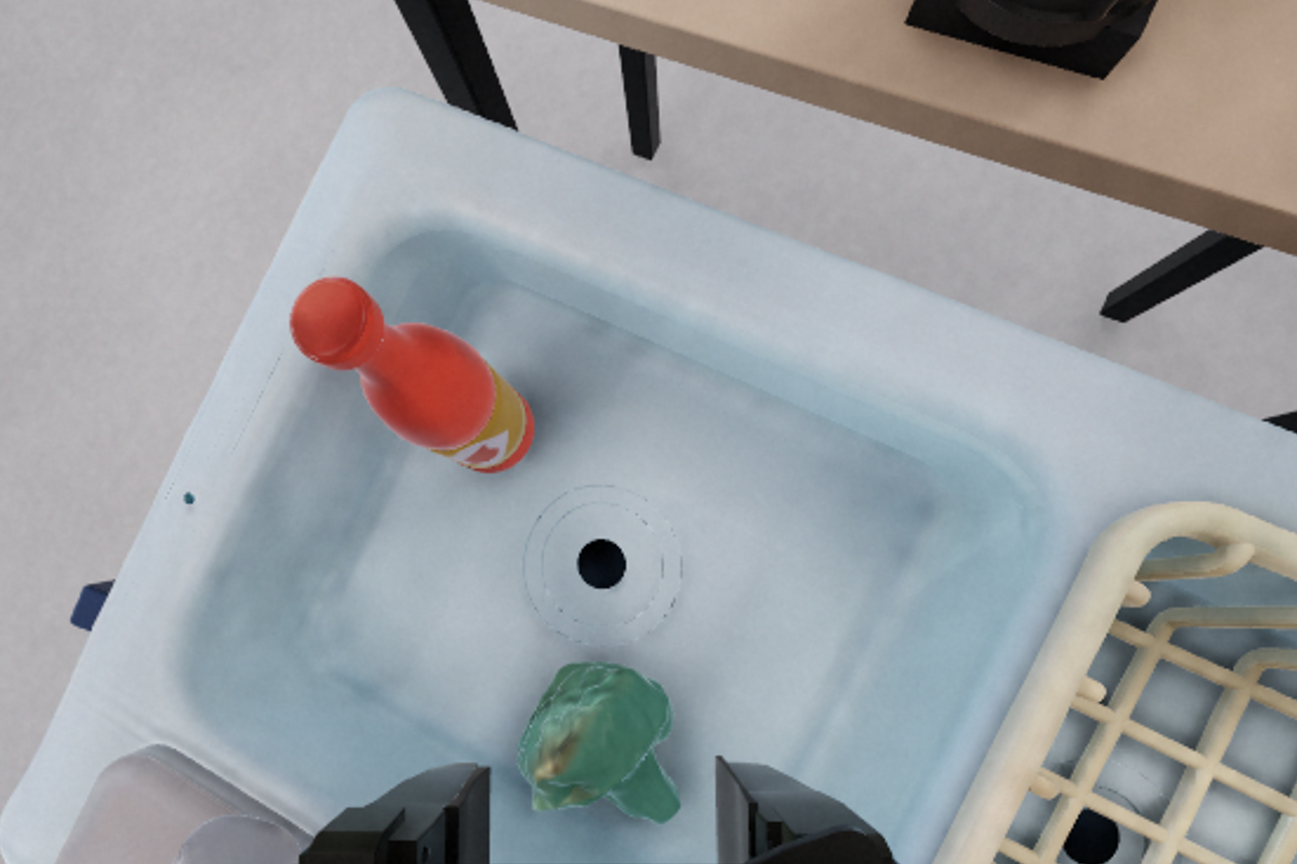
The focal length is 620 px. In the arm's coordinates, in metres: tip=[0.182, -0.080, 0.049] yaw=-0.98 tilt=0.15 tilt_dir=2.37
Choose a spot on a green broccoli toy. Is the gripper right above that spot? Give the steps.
Green broccoli toy: at (599, 726)
Where the gripper would land: (612, 760)
Offset right in the picture ≈ -0.004 m
Offset up in the picture ≈ 0.010 m
Picture right, in the arm's axes = (cos(yaw), sin(yaw)) = (cos(-0.98), sin(-0.98)) = (0.557, -0.830)
Picture up, in the arm's axes = (-sin(yaw), cos(yaw)) = (0.830, 0.557)
Move = offset right × picture right + offset up × picture up = -0.004 × (0.557, -0.830) + 0.010 × (0.830, 0.557) = (0.006, 0.009) m
Goal = tip + move = (0.182, -0.080) + (0.006, 0.009) = (0.188, -0.071) m
Length of the move = √(0.006² + 0.009²) = 0.011 m
Lined up (within 0.02 m)? 0.011 < 0.02, so yes
